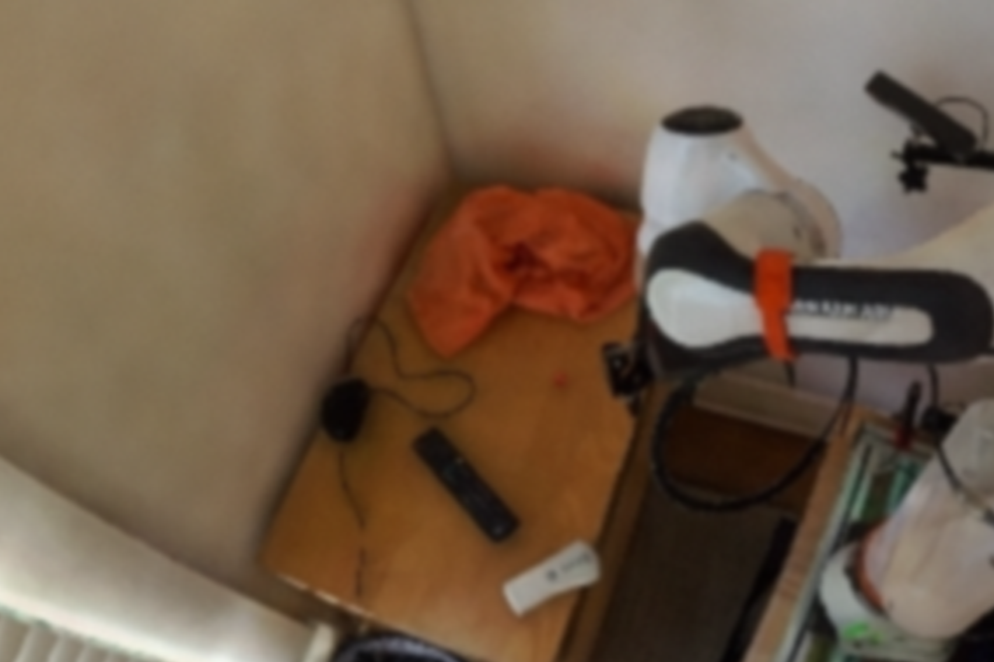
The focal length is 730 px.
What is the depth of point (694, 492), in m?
1.766
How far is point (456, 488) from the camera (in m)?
1.028
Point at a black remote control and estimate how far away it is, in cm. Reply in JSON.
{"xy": [460, 474], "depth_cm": 104.0}
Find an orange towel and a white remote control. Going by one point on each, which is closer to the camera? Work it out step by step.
Orange towel: pixel (495, 246), depth: about 114.0 cm
White remote control: pixel (533, 593), depth: about 92.6 cm
Depths: 92.6 < 114.0
Closer: white remote control
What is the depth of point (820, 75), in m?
0.967
